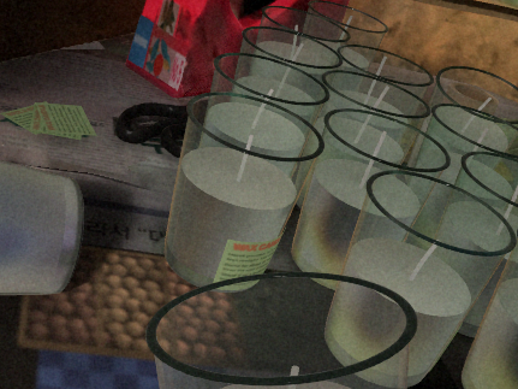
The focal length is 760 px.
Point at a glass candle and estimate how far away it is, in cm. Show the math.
Position in the image: (216, 213)
Edge pixels: (175, 183), (295, 202)
Size in pixels = √((295 − 175)² + (202 − 183)²) = 121 px
Actual size ≈ 5.9 cm
Distance from the camera = focal length × actual size ÷ size in pixels = 760 × 5.9 ÷ 121 = 37.1 cm
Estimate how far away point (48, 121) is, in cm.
48.8
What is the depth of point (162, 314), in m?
0.21
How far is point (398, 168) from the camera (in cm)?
37.2
